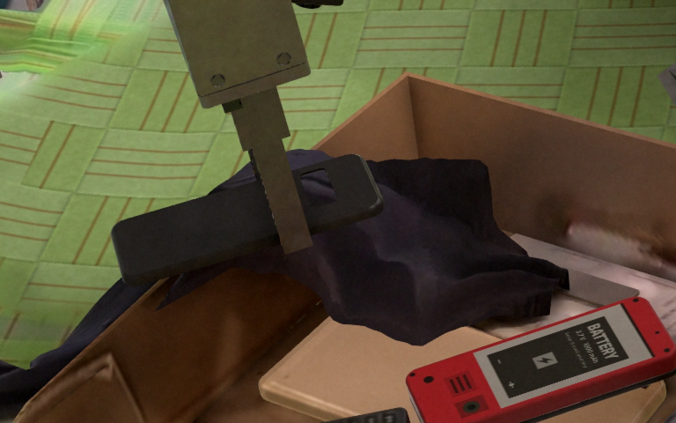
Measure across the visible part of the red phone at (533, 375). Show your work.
Physical size ≈ 11.3 cm
Opposite edges: (417, 415), (667, 331)
Apparent size = √((667 - 417)² + (415 - 331)²) = 264 px
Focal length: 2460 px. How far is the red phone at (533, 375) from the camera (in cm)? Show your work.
Depth = focal length × physical size / apparent size = 2460 × 11.3 / 264 = 105.3 cm
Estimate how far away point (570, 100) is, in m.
1.261
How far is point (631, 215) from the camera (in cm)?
112.3
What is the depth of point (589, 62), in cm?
128.7
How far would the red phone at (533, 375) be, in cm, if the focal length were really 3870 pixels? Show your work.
Depth = focal length × physical size / apparent size = 3870 × 11.3 / 264 = 165.6 cm
